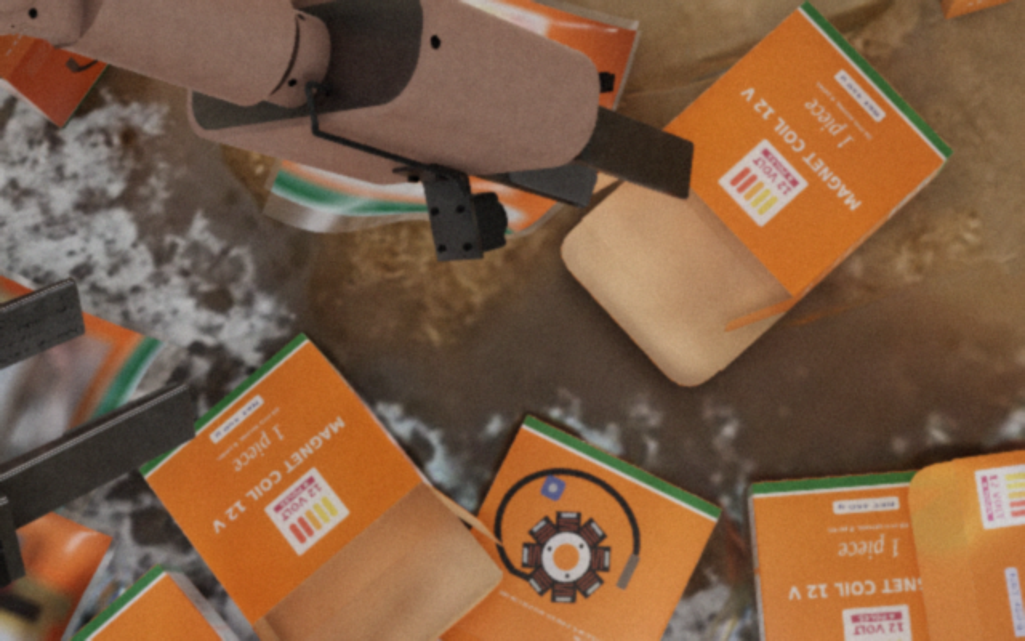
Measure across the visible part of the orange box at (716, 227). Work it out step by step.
Actual size ≈ 17.8 cm
Edges: (615, 320), (882, 77)
Size in pixels = √((882 − 615)² + (320 − 77)²) = 361 px
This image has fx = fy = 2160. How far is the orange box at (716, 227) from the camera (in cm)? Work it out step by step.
Depth = focal length × actual size ÷ size in pixels = 2160 × 17.8 ÷ 361 = 106.5 cm
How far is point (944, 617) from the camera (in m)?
1.015
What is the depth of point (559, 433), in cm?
103.9
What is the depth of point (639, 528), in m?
1.031
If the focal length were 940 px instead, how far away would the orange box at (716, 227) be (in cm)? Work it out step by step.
Depth = focal length × actual size ÷ size in pixels = 940 × 17.8 ÷ 361 = 46.3 cm
